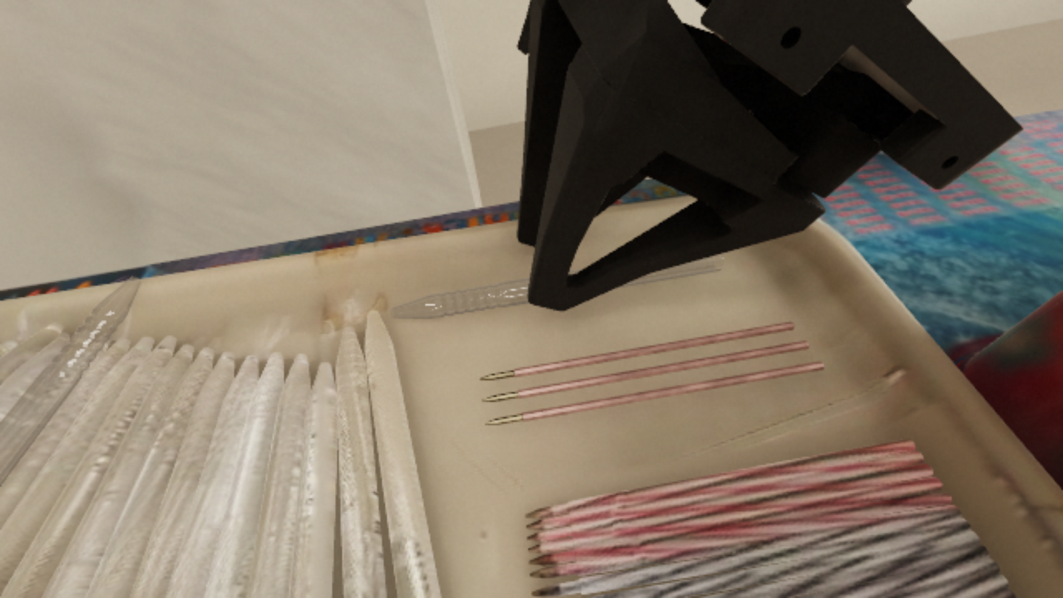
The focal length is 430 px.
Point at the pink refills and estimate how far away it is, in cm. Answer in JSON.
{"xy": [623, 529], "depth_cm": 11.0}
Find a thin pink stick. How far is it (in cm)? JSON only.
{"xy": [715, 384], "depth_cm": 13.3}
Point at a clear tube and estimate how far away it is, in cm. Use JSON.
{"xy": [502, 294], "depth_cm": 15.7}
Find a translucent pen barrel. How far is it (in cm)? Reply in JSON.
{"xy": [356, 552], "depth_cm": 10.7}
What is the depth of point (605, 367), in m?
0.143
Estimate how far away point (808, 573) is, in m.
0.101
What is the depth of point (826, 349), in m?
0.140
